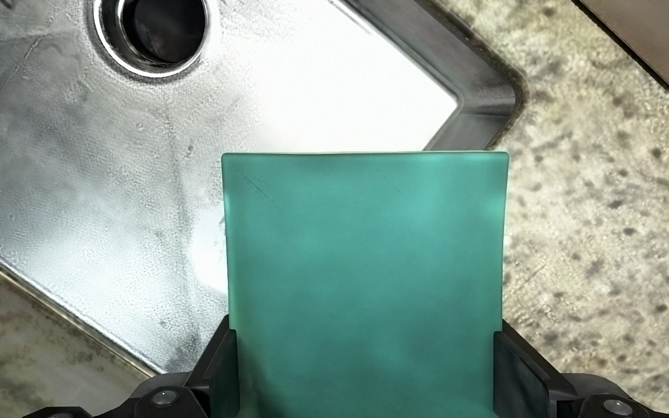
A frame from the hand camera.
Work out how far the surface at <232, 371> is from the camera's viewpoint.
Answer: 12 cm
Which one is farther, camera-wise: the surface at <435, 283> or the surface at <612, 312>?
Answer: The surface at <612, 312>
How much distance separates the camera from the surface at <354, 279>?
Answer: 12 cm
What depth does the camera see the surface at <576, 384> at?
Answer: 11 cm
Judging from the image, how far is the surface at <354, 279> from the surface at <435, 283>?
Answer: 2 cm
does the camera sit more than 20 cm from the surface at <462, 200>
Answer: No
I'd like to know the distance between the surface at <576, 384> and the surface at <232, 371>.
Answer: 8 cm
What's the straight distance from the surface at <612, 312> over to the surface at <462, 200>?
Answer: 22 cm
